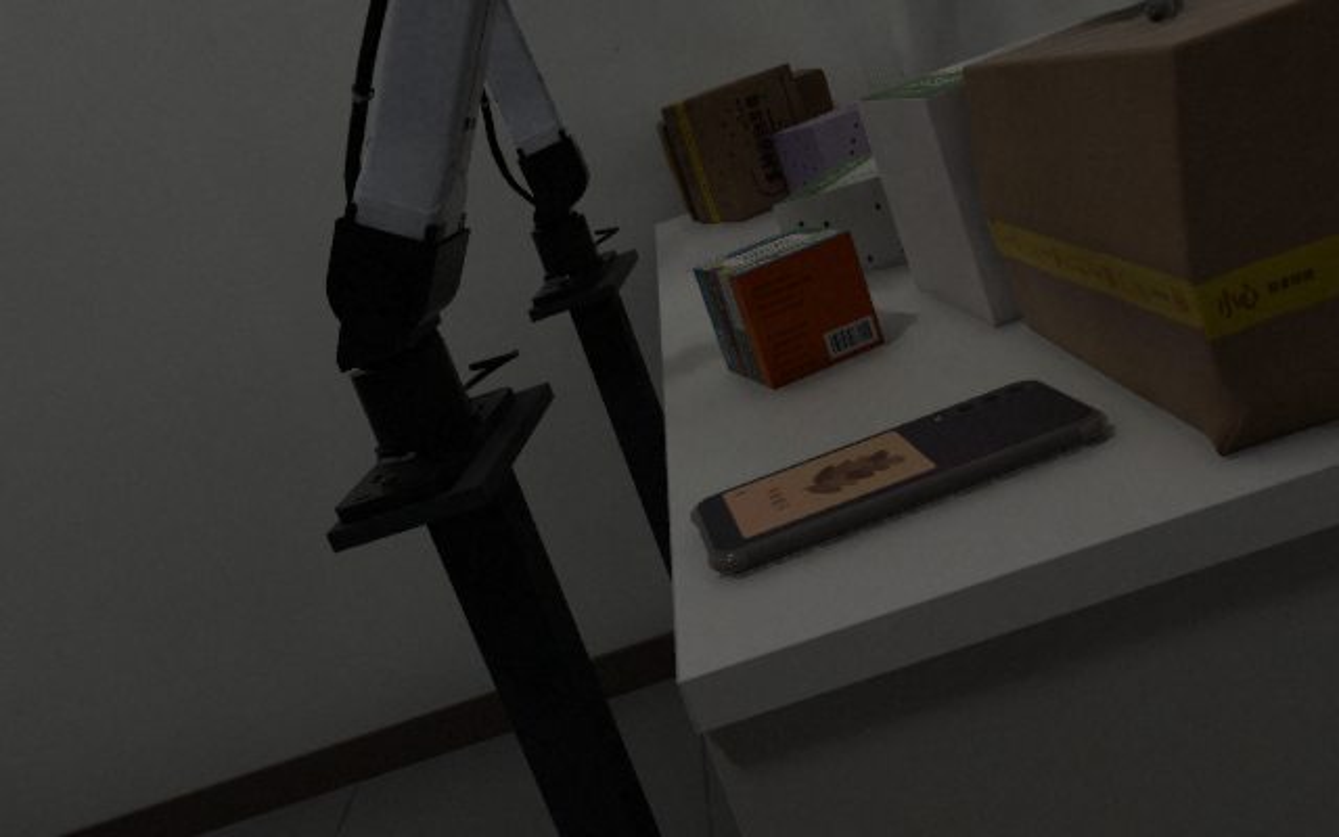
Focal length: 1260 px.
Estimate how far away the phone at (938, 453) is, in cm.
51.3
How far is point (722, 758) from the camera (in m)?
0.444
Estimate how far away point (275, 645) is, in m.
2.039
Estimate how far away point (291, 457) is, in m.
1.959
